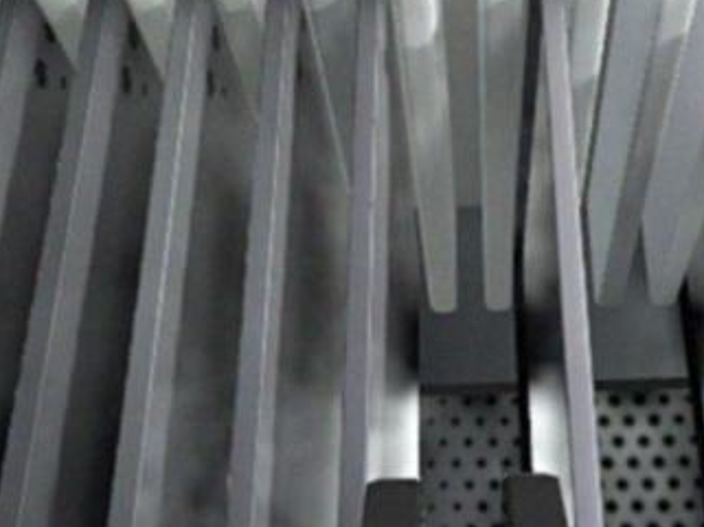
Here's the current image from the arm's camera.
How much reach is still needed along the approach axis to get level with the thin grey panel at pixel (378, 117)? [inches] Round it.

About 4 in.

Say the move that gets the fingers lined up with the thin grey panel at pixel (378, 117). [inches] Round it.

1 in to the left, then 1 in up.

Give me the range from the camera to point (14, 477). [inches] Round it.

About 8 in.

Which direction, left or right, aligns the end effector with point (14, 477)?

Left.

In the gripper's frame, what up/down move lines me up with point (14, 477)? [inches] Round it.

1 in down.

